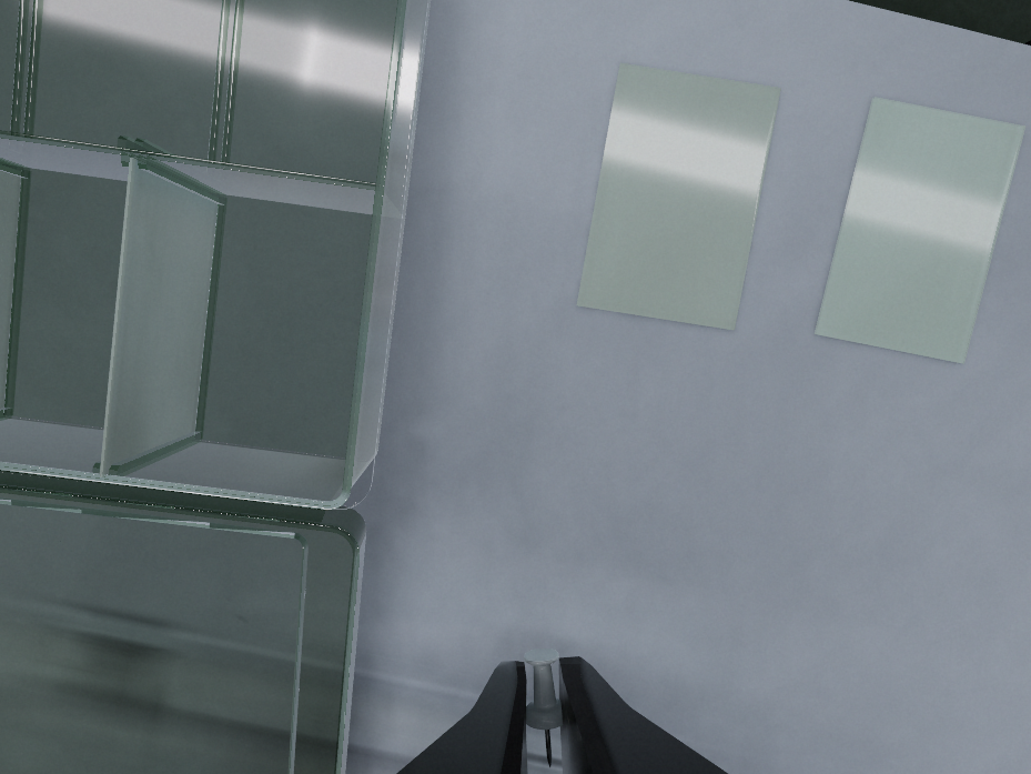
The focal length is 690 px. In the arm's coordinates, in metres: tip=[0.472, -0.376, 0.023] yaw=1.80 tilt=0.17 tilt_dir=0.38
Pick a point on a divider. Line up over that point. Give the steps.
Divider: at (917, 215)
Where the gripper would land: (533, 622)
Gap right in the picture ~ 0.097 m
Gap up in the picture ~ 0.108 m
Picture right, in the arm's axes = (cos(yaw), sin(yaw)) = (cos(1.80), sin(1.80)) = (-0.227, 0.974)
Picture up, in the arm's axes = (-sin(yaw), cos(yaw)) = (-0.974, -0.227)
Move = gap right * picture right + gap up * picture up = 0.097 * (-0.227, 0.974) + 0.108 * (-0.974, -0.227) = (-0.127, 0.070) m
Goal = tip + move = (0.472, -0.376) + (-0.127, 0.070) = (0.345, -0.306) m
Distance to move = sqrt((-0.127)**2 + 0.070**2) = 0.145 m
Lined up before moving (within 0.02 m)? 0.145 >= 0.02, so no
